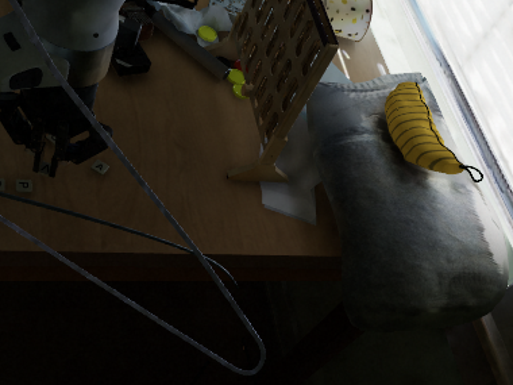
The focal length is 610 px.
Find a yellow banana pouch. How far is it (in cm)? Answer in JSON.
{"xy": [421, 127], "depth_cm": 85.9}
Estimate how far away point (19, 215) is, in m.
0.740
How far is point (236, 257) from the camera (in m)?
0.824
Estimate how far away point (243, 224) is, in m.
0.848
